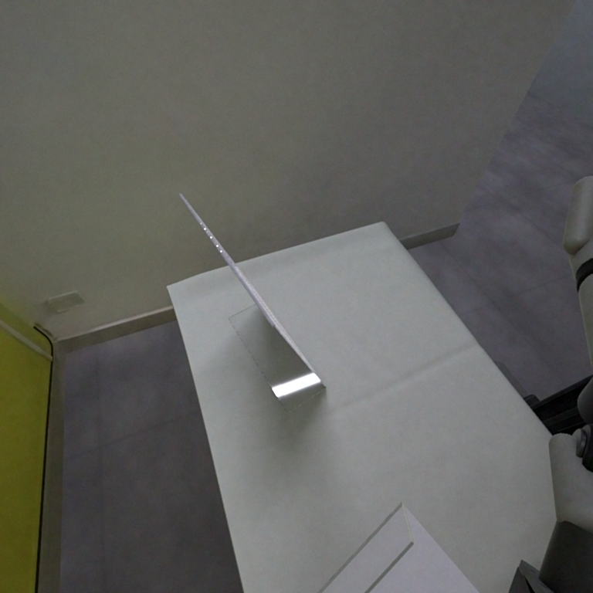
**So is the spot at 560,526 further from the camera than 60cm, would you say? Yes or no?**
no

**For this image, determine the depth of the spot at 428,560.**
approximately 25.9cm

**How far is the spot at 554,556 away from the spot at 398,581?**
approximately 11.3cm

